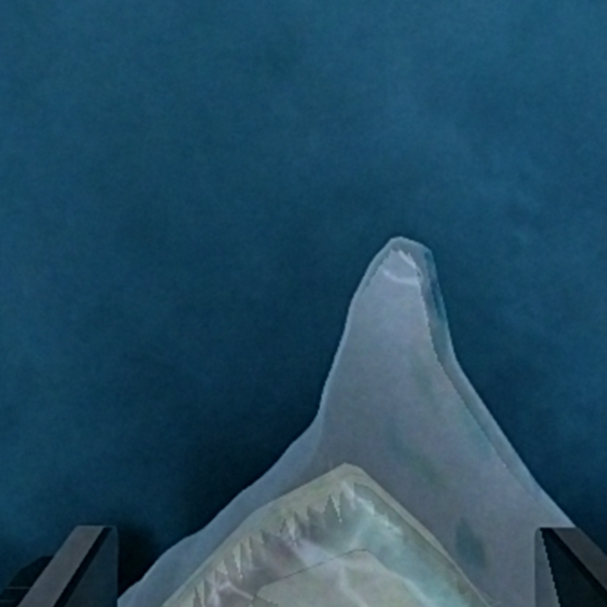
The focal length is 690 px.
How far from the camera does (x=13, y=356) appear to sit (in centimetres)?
14.7

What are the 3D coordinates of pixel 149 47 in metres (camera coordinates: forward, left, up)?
(0.140, 0.033, 0.055)

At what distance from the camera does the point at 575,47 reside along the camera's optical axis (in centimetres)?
14.2

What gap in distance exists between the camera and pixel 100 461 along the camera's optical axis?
15.0 cm

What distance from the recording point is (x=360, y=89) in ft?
0.467

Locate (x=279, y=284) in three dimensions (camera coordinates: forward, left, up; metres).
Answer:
(0.147, 0.005, 0.005)

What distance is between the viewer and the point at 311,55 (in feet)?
0.463

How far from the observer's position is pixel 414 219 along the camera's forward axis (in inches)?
5.74

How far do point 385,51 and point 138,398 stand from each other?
90 millimetres

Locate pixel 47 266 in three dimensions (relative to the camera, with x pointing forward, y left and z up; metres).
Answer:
(0.145, 0.054, 0.009)

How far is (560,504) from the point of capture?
0.504 feet

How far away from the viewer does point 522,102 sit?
0.143 m

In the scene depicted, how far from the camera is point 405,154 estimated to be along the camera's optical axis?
14.4 centimetres
